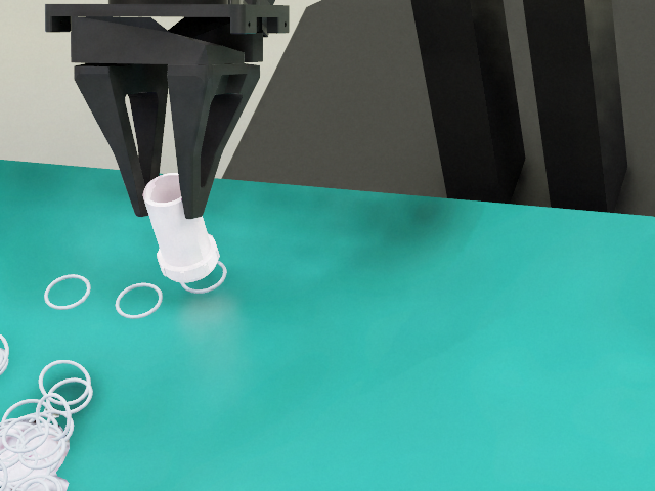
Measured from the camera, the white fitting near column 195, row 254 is 96.2 cm away.
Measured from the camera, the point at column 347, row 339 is 94.8 cm away.
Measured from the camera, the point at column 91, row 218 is 104.4 cm away.
